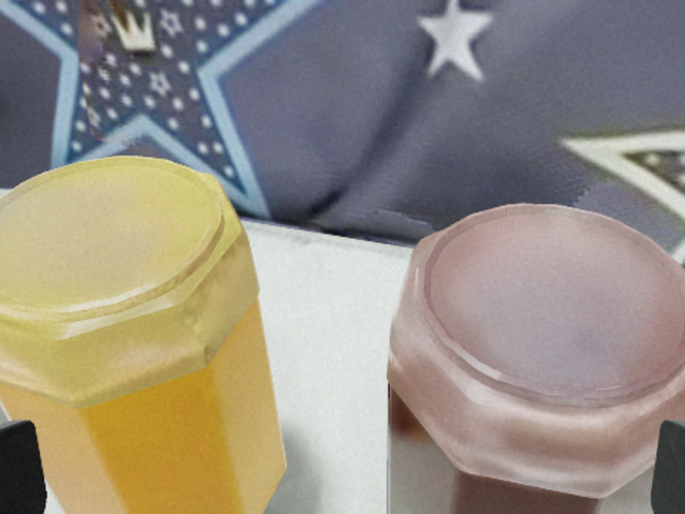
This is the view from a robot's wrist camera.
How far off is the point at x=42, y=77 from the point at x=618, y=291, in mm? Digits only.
288
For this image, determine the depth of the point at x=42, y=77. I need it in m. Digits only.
0.335
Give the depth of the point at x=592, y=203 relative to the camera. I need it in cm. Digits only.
29.3
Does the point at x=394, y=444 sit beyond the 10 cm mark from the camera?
Yes.
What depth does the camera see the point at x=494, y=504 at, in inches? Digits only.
5.8
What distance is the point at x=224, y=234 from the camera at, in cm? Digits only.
17.1
